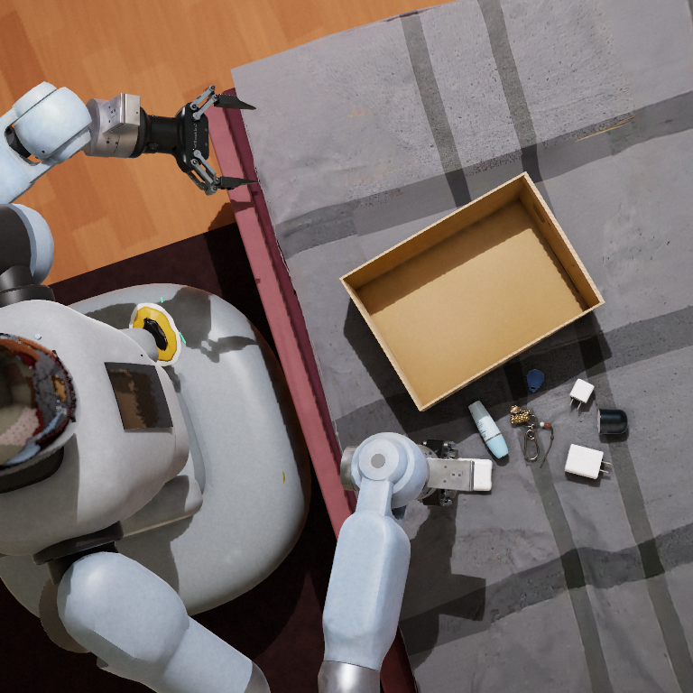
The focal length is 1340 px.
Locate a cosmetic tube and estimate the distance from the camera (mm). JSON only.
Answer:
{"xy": [476, 407], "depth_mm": 1969}

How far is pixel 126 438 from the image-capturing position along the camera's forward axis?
4.788 feet

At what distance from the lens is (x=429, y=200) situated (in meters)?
2.026

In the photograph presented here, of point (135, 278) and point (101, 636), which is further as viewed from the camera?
point (135, 278)

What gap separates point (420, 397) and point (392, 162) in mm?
361

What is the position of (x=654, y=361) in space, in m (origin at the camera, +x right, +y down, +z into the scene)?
(0.455, 0.022, 1.972)

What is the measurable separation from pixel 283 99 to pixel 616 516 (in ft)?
2.643

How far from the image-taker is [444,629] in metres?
1.943

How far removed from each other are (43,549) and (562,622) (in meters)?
0.816

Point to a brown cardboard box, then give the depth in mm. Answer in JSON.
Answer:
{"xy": [443, 336], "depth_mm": 2001}

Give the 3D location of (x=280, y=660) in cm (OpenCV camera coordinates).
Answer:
(-12.0, 57.0, 242.0)

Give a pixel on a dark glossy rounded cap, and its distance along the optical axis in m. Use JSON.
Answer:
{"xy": [613, 419], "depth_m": 1.940}

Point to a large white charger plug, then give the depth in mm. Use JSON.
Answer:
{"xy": [592, 458], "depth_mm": 1940}

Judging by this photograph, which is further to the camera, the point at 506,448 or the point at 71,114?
the point at 506,448

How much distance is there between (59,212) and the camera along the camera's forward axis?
8.364ft

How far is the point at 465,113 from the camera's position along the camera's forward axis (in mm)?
2033

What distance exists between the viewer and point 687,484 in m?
1.942

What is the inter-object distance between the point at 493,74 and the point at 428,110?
4.43 inches

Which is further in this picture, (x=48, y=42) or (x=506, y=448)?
(x=48, y=42)

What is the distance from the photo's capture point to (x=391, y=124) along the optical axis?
6.700ft

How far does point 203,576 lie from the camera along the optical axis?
2.177m

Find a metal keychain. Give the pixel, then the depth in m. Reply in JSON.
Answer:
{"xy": [522, 417], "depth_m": 1.975}
